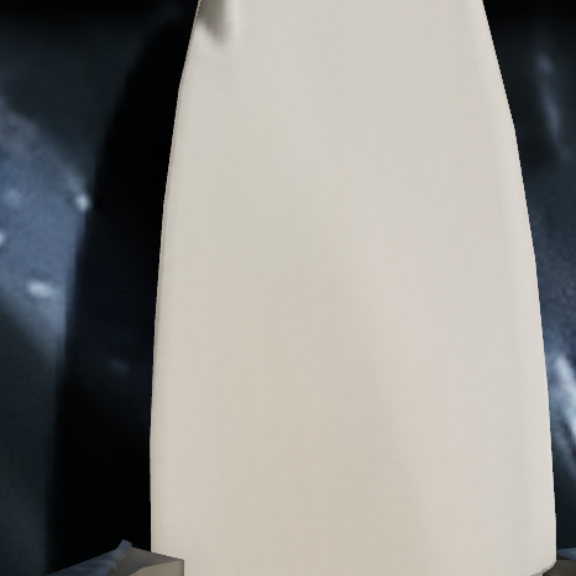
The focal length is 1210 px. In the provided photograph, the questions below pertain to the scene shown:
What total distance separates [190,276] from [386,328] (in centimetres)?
1.6

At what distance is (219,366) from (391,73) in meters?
0.025

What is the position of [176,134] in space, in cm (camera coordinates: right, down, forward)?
(-0.9, -1.2, 9.4)

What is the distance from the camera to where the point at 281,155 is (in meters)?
0.091

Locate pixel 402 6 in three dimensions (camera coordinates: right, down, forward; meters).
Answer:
(0.008, -0.020, 0.089)

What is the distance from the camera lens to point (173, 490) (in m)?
0.091

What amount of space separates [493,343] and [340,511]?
0.016 m

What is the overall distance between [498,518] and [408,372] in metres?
0.012

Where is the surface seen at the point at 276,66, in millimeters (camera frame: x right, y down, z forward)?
(-1, -17, 91)

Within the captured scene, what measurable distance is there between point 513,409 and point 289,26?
0.033 metres

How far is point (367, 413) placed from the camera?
3.42 inches

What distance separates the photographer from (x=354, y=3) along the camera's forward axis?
90mm

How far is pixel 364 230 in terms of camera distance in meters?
0.088

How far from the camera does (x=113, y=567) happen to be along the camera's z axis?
0.248 feet

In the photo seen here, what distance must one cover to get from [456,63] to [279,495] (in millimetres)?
34

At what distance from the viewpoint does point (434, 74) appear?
8.7 centimetres

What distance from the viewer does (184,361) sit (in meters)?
0.092

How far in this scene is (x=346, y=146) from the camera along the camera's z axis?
89 mm
